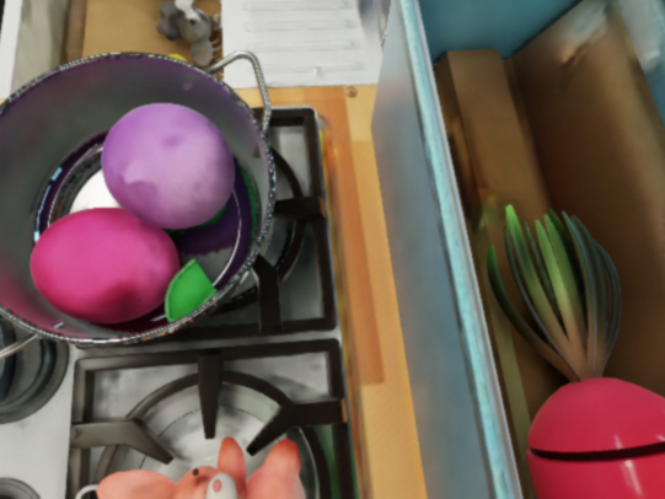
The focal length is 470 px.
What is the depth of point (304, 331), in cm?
25.4
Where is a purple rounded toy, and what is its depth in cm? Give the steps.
Position in the image: (167, 161)
Opposite edges: (102, 165), (234, 165)
Size in the image = 234 - 102 = 132 px
Actual size ~ 6.1 cm
Distance = focal length * actual size / size in the image = 470 * 6.1 / 132 = 21.7 cm
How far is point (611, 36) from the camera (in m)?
0.181
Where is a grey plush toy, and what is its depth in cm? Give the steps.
Position in the image: (197, 26)
Opposite edges: (160, 9), (209, 40)
Size in the image = sqrt((209 - 160)**2 + (40 - 9)**2) = 58 px
Actual size ~ 5.2 cm
Distance = focal length * actual size / size in the image = 470 * 5.2 / 58 = 42.1 cm
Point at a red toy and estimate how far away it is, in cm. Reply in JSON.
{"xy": [579, 444], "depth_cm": 12.7}
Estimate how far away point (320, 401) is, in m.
0.237
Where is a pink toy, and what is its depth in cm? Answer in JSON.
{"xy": [102, 242], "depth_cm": 21.0}
